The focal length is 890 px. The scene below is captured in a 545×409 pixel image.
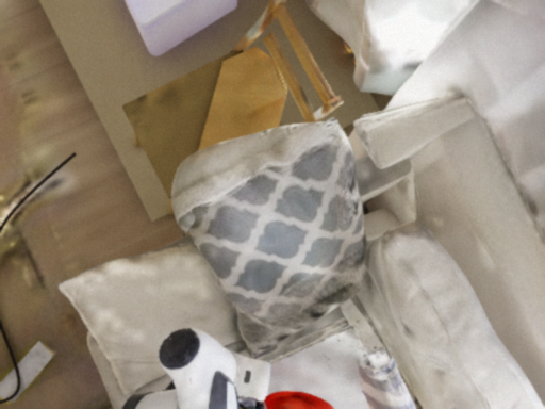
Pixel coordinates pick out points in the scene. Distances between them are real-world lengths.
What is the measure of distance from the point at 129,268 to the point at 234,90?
1.957 feet

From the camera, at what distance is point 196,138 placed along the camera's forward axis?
7.278ft

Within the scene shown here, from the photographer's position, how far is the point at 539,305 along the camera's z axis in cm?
179.2

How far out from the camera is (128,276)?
1829mm

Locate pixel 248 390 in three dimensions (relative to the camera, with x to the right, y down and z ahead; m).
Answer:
(-0.039, 0.300, 1.446)

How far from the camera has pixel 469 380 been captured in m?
1.718

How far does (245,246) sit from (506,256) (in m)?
0.525

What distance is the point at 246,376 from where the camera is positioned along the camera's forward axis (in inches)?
57.23

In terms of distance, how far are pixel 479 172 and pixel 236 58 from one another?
2.346 feet

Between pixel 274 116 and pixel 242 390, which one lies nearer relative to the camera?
pixel 242 390

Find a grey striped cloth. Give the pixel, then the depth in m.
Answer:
[381, 387], 1.534 m

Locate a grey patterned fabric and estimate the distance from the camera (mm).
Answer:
(285, 179), 1826 mm

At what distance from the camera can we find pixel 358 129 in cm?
191.0

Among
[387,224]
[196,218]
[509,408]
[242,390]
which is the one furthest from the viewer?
[387,224]

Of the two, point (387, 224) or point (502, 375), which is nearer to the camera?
point (502, 375)

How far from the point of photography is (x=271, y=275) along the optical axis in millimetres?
1835

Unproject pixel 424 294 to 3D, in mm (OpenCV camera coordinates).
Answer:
(295, 175, 1738)

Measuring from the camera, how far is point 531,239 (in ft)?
5.927

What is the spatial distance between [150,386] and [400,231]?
2.228 ft
